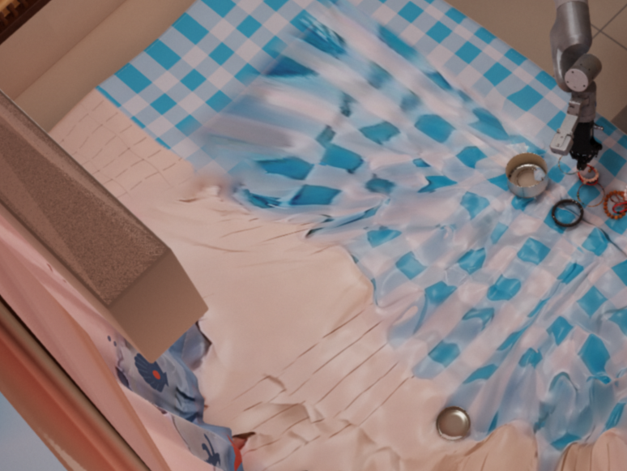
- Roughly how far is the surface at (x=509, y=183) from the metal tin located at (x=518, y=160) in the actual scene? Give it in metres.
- 0.07 m.
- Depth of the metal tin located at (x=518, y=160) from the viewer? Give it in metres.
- 3.64 m.
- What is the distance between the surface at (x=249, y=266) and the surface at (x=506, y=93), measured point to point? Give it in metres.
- 0.78 m.
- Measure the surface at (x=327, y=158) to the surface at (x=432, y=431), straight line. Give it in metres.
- 0.78 m.
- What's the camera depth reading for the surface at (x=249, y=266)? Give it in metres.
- 3.66 m.
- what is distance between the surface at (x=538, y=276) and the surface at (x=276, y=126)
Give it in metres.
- 0.80 m.
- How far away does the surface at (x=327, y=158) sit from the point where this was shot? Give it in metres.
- 3.78 m.
